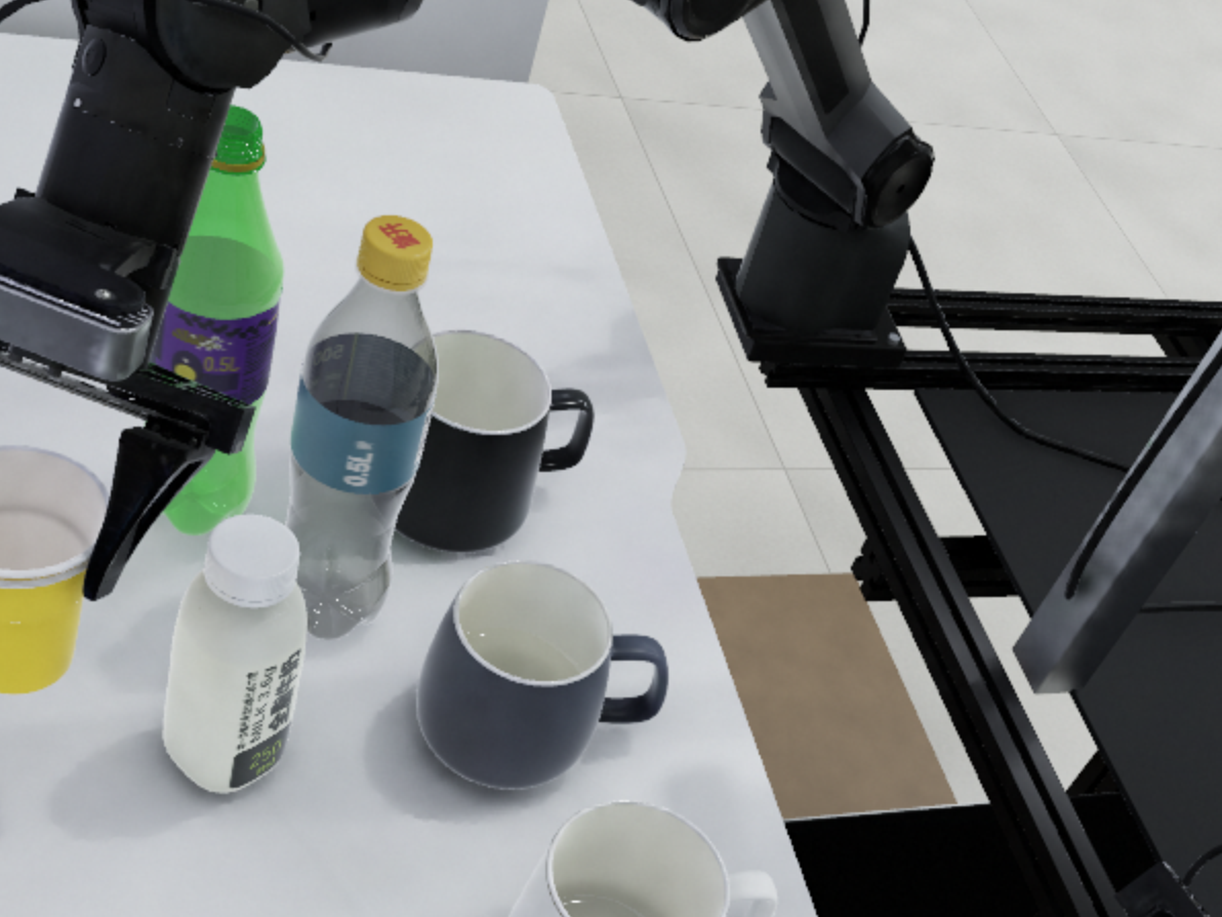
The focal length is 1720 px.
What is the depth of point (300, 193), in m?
1.135
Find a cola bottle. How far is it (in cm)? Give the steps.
Position in the image: (370, 472)
Edge pixels: (291, 438), (418, 467)
Apparent span = √((418 - 291)² + (467 - 438)²) = 130 px
Actual span ≈ 6.0 cm
Depth = focal length × actual span / apparent span = 1720 × 6.0 / 130 = 79.4 cm
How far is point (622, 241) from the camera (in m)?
2.405
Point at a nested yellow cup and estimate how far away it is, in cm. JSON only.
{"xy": [17, 501], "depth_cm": 71.3}
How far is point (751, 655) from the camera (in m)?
1.952
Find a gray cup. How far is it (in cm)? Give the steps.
Position in the image: (542, 688)
Edge pixels: (459, 773), (600, 599)
Apparent span = √((600 - 459)² + (773 - 599)²) = 224 px
Actual span ≈ 11.0 cm
Depth = focal length × actual span / apparent span = 1720 × 11.0 / 224 = 84.5 cm
